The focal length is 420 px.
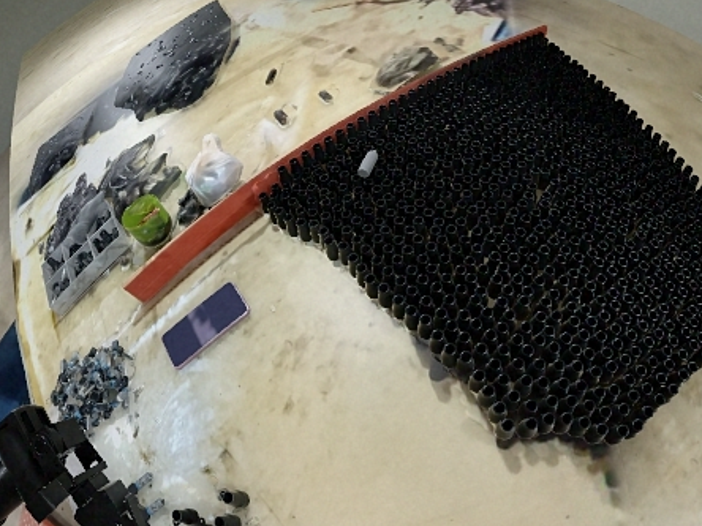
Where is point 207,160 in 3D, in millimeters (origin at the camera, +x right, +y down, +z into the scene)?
(-287, -206, 795)

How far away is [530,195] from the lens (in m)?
0.664

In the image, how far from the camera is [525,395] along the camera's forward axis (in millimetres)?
506

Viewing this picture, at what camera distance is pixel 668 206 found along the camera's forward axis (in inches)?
24.48

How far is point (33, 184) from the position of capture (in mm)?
1202

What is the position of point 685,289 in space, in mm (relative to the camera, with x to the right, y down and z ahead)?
(510, 25, 501)

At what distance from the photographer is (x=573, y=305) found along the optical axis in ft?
1.769

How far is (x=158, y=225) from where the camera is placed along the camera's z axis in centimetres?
80.3

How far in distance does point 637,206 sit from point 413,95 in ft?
1.658

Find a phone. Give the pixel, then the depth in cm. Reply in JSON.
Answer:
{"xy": [220, 318], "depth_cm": 68.5}

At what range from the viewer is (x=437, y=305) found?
2.021 feet

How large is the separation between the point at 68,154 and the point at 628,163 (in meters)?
1.613

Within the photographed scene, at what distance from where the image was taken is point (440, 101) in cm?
86.4

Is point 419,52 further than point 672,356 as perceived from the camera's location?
Yes

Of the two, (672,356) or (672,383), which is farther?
(672,356)

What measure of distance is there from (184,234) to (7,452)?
47.5 centimetres

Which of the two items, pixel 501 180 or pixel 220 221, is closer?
pixel 501 180

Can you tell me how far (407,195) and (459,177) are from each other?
0.098 metres
